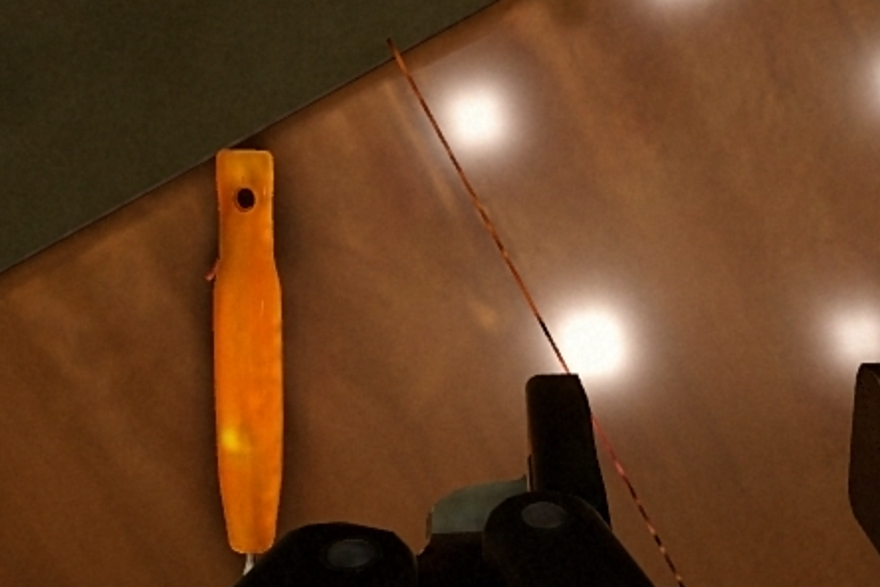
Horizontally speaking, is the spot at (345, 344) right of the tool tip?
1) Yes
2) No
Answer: 2
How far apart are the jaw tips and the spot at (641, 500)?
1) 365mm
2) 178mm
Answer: 2
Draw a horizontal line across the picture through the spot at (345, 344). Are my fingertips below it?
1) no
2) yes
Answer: 2
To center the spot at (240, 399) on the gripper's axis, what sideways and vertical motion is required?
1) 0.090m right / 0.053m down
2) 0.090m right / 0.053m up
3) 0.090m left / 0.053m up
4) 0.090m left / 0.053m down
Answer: 4
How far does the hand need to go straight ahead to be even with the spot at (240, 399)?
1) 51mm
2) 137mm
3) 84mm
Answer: 2
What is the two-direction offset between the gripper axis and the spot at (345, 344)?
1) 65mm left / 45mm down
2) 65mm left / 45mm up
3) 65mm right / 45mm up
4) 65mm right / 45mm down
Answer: 1
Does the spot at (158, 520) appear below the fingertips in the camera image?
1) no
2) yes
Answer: 2
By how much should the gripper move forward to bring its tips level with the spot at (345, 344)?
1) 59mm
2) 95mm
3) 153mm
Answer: 3
